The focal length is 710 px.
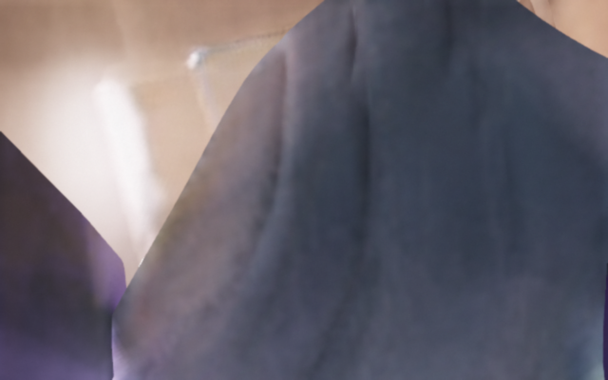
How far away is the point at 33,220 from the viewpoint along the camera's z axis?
6.5 cm

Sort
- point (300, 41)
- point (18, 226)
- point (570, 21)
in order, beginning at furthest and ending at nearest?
point (570, 21) > point (300, 41) > point (18, 226)

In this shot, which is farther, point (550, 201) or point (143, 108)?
point (143, 108)

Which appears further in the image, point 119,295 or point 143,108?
point 143,108

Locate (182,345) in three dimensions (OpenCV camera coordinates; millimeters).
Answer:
(-15, 19, 86)

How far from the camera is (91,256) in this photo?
0.081m

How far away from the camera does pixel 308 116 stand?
0.081 m

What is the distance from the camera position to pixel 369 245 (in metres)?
0.076

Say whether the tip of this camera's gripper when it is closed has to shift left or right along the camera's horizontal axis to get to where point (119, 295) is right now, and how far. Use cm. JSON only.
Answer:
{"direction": "left", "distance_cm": 2.7}

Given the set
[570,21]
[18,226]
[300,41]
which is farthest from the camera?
[570,21]

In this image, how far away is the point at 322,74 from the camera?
0.268 feet

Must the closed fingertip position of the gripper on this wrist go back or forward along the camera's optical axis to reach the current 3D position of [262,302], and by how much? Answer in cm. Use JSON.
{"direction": "back", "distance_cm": 1.8}

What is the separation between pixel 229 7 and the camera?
35.4 centimetres

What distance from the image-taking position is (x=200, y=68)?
1.144 feet

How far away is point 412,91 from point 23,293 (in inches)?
1.72

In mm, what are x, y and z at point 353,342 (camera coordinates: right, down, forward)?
(5, 16, 74)

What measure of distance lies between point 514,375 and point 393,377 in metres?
0.013

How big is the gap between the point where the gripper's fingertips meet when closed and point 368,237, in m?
0.023

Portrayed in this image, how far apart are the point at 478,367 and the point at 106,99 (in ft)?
0.987

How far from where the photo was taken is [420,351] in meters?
0.072

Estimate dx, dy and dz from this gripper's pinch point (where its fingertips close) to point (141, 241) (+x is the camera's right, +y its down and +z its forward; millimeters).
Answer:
(-80, 10, 238)

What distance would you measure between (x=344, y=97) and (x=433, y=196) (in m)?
0.016

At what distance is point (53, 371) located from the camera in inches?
2.78

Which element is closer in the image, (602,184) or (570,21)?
(602,184)

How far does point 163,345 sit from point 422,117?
0.042m

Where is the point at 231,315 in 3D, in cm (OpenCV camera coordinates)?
(-0.8, 1.5, 8.2)

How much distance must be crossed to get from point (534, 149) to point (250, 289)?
0.114ft
